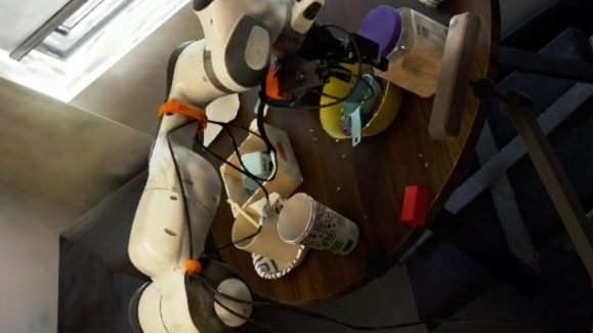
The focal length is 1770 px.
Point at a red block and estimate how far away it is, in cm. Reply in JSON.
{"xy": [412, 200], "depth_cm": 291.6}
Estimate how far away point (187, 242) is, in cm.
253.4
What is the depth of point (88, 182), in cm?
468.5
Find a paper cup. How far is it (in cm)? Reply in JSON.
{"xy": [301, 205], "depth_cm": 303.2}
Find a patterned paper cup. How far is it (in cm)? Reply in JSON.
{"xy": [333, 236], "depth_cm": 299.7}
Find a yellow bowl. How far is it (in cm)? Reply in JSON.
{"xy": [383, 121], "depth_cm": 304.2}
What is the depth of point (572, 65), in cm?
329.7
